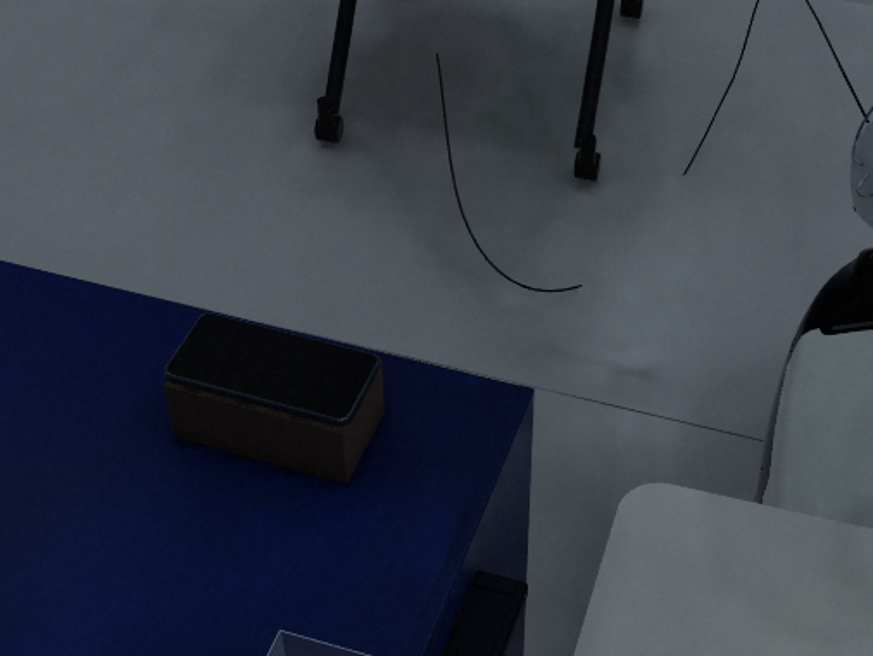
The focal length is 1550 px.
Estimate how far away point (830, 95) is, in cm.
303.9
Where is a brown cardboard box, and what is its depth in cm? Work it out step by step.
Location: (295, 451)
Opposite edges: (174, 436), (377, 424)
Size in the image = √((377 − 174)² + (436 − 424)²) = 203 px
Physical size ≈ 16.5 cm
Depth = focal length × physical size ÷ size in the image = 1550 × 16.5 ÷ 203 = 126.0 cm
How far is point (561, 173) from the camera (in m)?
2.852
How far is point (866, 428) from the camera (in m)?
1.936
